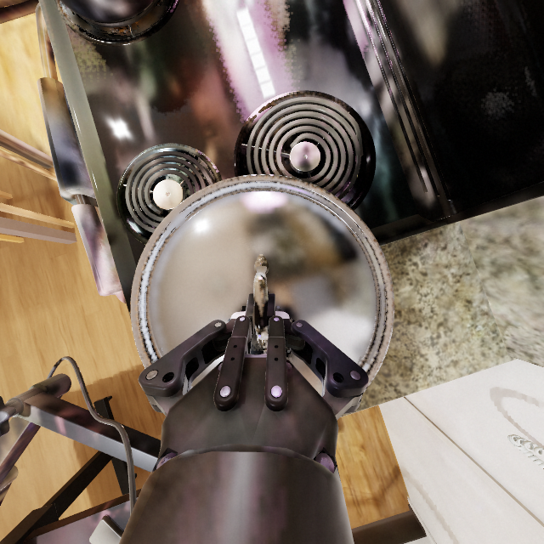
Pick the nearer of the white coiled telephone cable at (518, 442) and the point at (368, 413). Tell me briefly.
The white coiled telephone cable at (518, 442) is closer.
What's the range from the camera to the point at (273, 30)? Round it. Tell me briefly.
Maybe 30 cm.
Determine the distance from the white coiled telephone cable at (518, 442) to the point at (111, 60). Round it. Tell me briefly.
About 97 cm.
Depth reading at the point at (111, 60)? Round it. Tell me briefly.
Estimated at 30 cm.
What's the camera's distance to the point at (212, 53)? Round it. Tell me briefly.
It's roughly 30 cm from the lens.
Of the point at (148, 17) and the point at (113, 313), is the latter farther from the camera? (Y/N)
Y
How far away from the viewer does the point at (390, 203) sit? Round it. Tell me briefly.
Maybe 29 cm.
